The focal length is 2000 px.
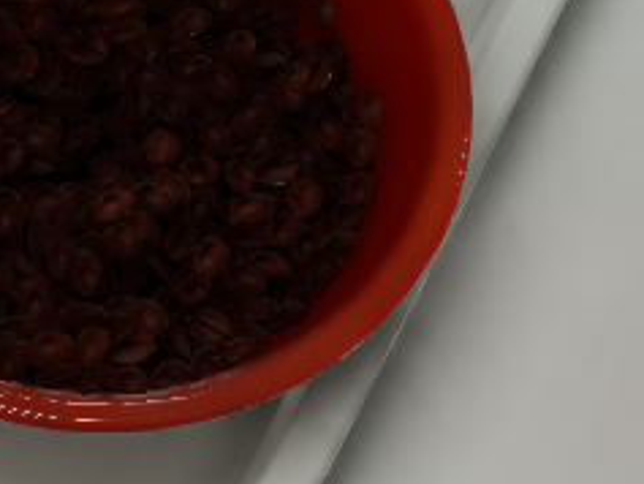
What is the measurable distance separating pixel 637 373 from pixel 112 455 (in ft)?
0.420

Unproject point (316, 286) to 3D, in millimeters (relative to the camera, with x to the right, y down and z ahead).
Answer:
(-1, 10, 444)

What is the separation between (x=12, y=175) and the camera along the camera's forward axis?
46.8 cm

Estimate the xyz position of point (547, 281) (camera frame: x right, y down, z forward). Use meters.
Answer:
(0.055, 0.010, 0.493)

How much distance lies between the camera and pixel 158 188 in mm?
451

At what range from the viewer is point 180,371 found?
42.9cm

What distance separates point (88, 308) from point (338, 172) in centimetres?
7.7

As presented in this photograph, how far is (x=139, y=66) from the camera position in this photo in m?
0.474

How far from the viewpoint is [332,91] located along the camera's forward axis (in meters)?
0.474

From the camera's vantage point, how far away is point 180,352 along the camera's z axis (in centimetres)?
43.8

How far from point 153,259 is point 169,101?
0.040 meters

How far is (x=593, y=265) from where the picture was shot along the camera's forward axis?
49.7cm

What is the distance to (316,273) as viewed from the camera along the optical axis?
1.467 feet

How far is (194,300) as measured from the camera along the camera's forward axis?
0.441 metres

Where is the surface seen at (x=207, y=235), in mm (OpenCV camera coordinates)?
(-26, -2, 460)
